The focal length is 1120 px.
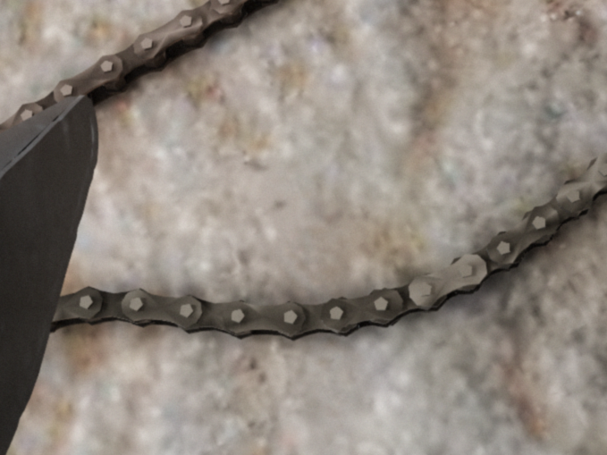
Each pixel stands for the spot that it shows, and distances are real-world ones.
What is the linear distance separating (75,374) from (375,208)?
0.088 meters

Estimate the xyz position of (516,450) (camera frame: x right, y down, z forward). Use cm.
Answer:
(5.1, 5.4, 26.9)

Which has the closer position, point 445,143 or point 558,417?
point 558,417

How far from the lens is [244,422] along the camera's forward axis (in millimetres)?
280

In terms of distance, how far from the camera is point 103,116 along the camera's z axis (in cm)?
31.2

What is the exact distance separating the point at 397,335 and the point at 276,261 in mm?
37

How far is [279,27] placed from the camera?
0.314m

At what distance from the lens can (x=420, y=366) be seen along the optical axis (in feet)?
0.916

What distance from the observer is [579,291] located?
28.1 cm

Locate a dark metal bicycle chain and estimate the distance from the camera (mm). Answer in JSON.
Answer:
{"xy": [97, 307], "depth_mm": 283}

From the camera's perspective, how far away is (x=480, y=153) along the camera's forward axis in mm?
296

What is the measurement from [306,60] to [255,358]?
85mm

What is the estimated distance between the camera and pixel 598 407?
27.0cm

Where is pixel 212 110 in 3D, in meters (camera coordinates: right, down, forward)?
(-0.025, -0.032, 0.309)

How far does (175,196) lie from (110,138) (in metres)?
0.026

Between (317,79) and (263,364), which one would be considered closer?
(263,364)

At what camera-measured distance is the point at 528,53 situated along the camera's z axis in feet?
0.995

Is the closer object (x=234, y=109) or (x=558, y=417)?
(x=558, y=417)
